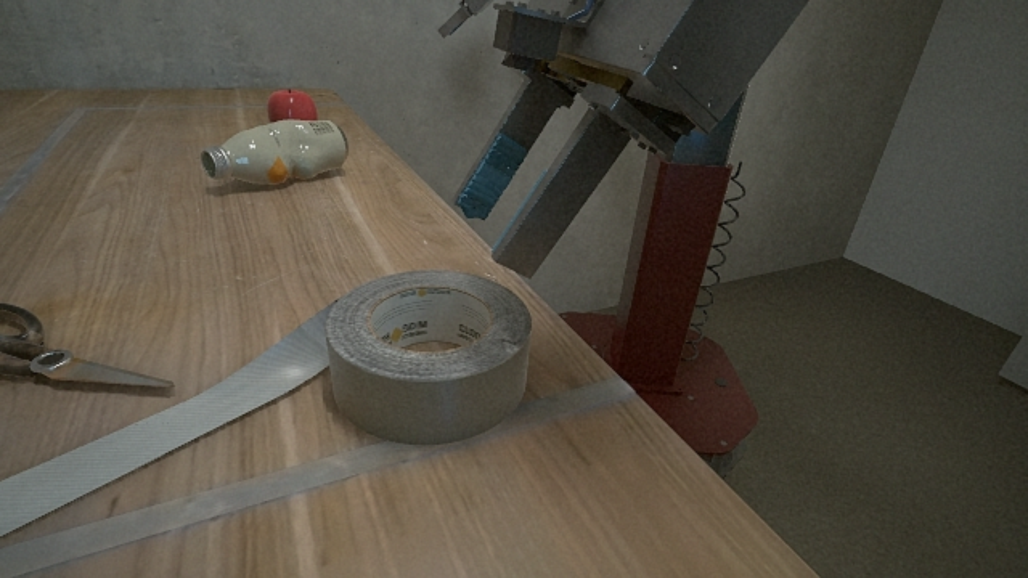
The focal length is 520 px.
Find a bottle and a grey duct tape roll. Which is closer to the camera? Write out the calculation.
Bottle: at (297, 146), depth ≈ 66.7 cm
Grey duct tape roll: at (383, 370), depth ≈ 28.3 cm
Comparison: 28.3 < 66.7
Closer: grey duct tape roll
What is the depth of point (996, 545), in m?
1.279
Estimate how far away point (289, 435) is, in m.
0.301
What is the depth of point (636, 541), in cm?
25.6
